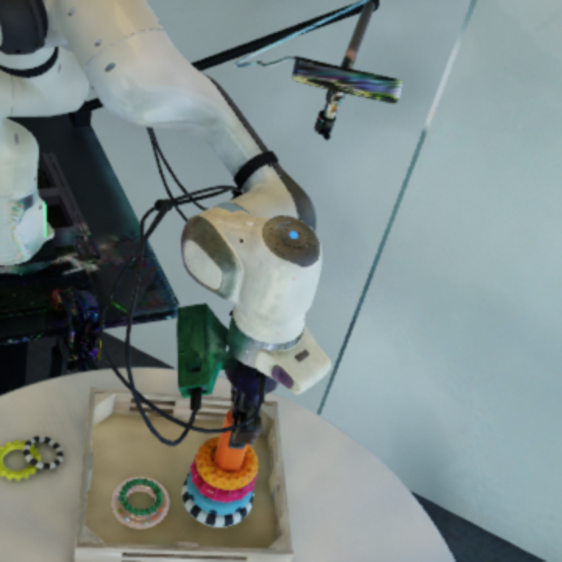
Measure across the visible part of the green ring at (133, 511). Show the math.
Physical span ≈ 6.2 cm
Edge pixels: (120, 502), (161, 492)
Span in pixels = √((161 - 120)² + (502 - 492)²) = 42 px
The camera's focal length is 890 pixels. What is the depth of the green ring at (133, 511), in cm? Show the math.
Depth = focal length × physical span / span in pixels = 890 × 6.2 / 42 = 131.4 cm
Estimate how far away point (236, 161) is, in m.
1.122
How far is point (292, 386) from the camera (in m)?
1.052
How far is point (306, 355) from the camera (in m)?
1.068
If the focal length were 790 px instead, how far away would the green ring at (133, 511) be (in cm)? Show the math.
Depth = focal length × physical span / span in pixels = 790 × 6.2 / 42 = 116.6 cm
